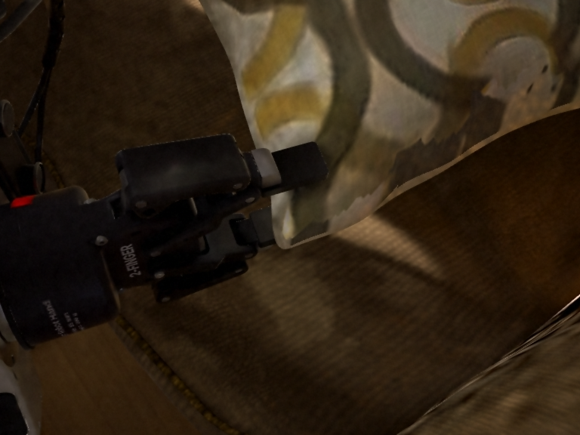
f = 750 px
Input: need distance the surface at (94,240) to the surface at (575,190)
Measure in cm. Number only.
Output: 40.7
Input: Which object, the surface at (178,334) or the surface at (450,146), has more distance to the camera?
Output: surface at (178,334)
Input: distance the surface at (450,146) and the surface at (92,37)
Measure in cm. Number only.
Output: 36.3
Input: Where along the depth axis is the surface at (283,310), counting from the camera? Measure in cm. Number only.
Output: 55.9
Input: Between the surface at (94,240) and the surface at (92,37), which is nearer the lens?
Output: surface at (94,240)
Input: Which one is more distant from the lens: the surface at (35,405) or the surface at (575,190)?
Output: surface at (575,190)
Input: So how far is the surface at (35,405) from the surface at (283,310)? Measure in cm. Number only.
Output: 20.4
